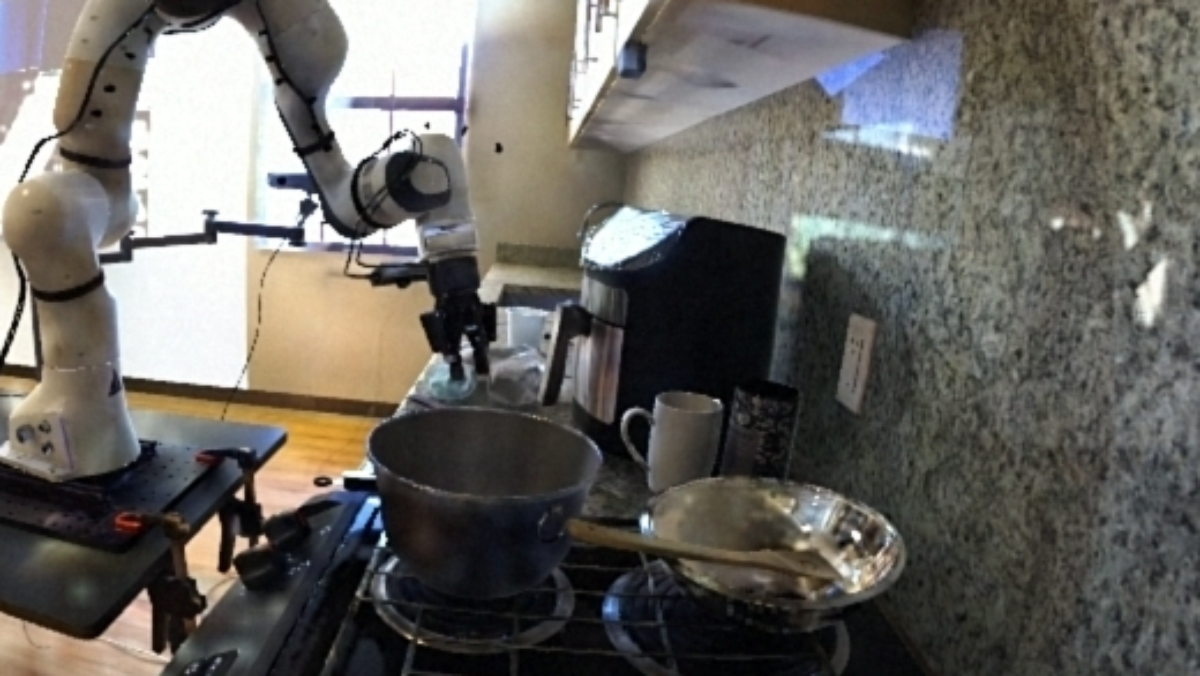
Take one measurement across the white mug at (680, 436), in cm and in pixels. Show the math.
True size ≈ 12.3 cm
Opposite edges: (630, 452), (721, 424)
Size in the image = √((721 − 630)² + (452 − 424)²) = 95 px
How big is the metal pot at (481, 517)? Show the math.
True size ≈ 15.9 cm
Opposite edges: (380, 502), (583, 502)
Size in the image = 583 − 380 = 203 px
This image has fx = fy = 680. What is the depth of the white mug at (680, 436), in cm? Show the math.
Distance from the camera = focal length × true size ÷ size in the image = 680 × 12.3 ÷ 95 = 88.0 cm
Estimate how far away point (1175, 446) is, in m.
0.263
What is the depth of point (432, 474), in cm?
64.5
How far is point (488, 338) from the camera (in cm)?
101.4
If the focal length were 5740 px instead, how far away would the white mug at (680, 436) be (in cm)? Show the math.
Distance from the camera = focal length × true size ÷ size in the image = 5740 × 12.3 ÷ 95 = 743.2 cm
